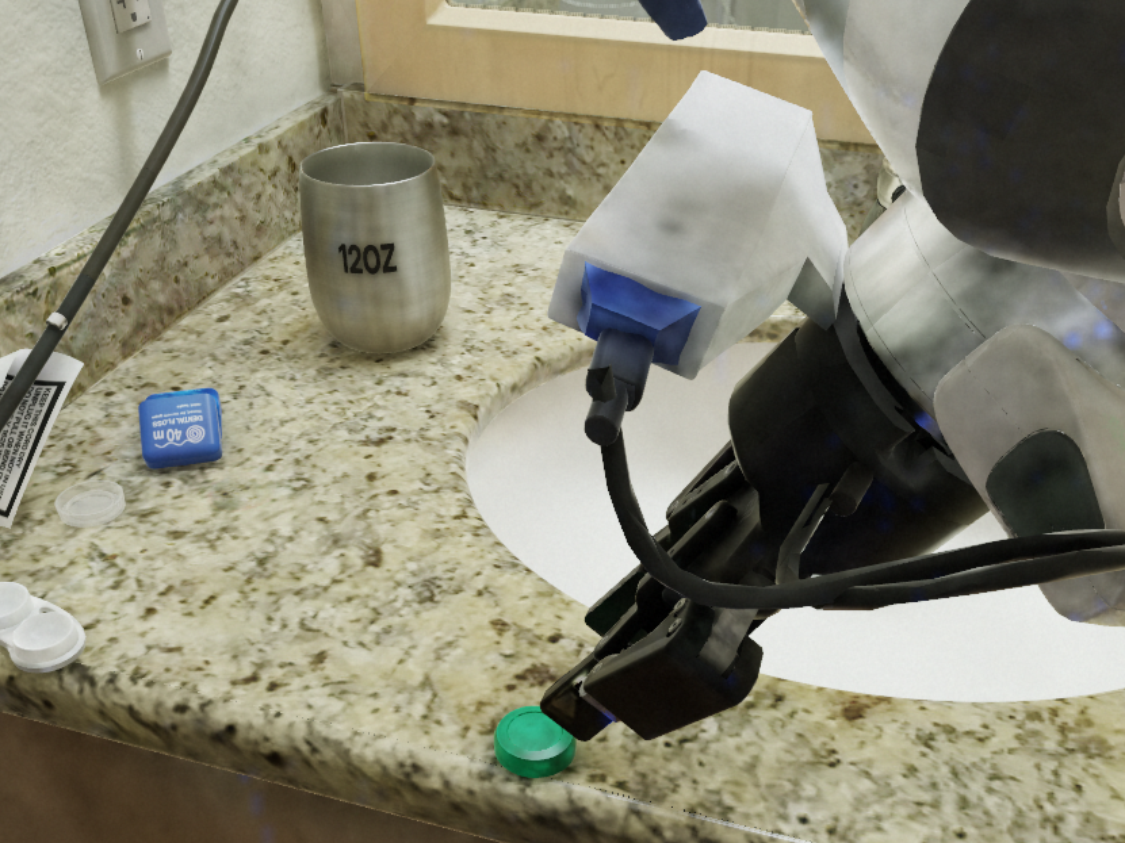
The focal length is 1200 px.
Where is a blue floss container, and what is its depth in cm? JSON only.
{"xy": [161, 424], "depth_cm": 63.1}
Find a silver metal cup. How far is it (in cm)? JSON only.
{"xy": [355, 297], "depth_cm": 70.3}
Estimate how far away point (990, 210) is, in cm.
19.9
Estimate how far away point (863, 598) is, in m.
0.234
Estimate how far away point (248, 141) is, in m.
0.833
